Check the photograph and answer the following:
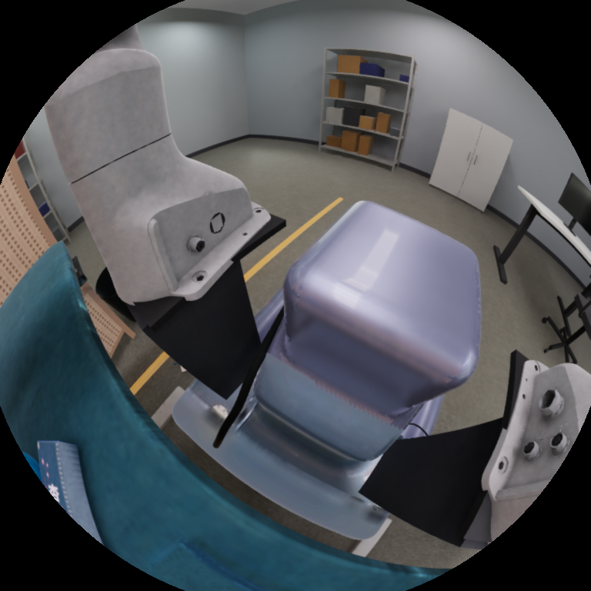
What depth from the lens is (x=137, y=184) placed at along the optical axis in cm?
12.1

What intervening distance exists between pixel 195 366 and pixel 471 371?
1.089 ft

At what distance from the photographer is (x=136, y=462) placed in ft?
0.33

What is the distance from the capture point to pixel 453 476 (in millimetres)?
136

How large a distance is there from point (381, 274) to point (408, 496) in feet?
0.99

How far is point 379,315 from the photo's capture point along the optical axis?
16.0cm

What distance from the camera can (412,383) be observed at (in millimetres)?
171

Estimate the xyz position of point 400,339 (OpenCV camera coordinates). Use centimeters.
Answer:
(8.2, 3.4, 15.3)

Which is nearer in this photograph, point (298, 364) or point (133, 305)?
point (133, 305)

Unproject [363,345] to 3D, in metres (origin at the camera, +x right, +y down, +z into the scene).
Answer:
(0.058, 0.043, 0.175)

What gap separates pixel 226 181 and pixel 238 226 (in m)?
0.06

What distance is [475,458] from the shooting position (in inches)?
5.00

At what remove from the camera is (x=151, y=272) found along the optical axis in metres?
0.17

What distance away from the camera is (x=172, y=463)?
0.11 m

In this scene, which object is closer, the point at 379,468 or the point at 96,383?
the point at 96,383

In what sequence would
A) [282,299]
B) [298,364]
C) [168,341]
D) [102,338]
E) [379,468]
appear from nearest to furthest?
1. [168,341]
2. [298,364]
3. [379,468]
4. [282,299]
5. [102,338]

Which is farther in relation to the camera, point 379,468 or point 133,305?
point 379,468

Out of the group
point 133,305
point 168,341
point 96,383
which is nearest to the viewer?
point 96,383

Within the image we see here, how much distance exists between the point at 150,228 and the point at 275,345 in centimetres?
24.1

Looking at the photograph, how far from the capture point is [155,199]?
0.456 ft

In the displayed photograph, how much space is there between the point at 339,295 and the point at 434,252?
0.435 feet

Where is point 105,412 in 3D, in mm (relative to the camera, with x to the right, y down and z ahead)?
(-168, 104, 119)

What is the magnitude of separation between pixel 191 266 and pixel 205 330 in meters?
0.10
